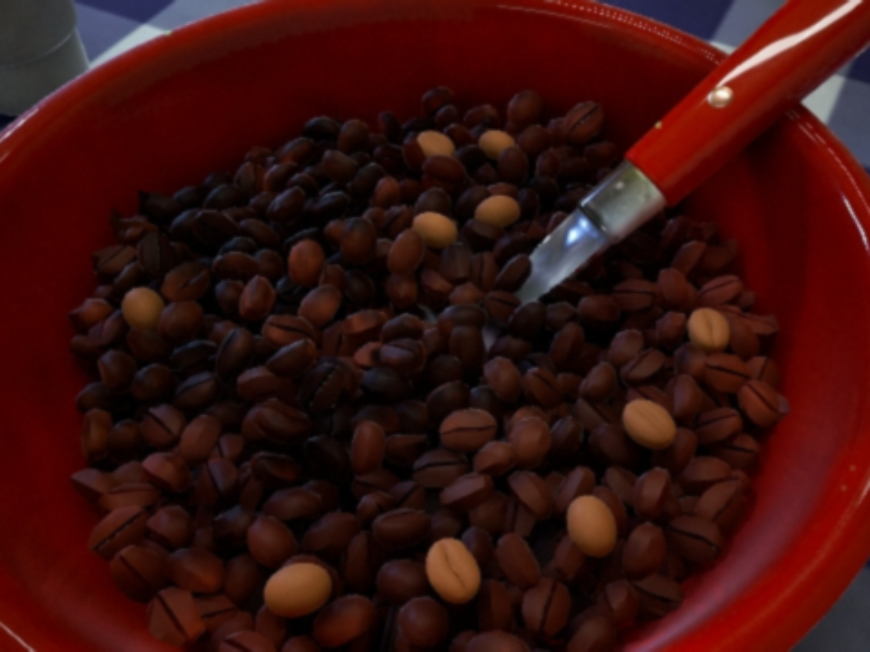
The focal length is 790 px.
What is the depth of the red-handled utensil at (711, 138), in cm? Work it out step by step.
True size ≈ 1.5 cm
Edges: (681, 101), (729, 159)
Apparent size = sqrt((729 - 681)^2 + (159 - 101)^2) = 75 px
Depth = focal length * true size / apparent size = 790 * 1.5 / 75 = 15.8 cm
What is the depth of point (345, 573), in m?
0.126
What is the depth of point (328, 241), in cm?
16.5
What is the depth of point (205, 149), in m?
0.176
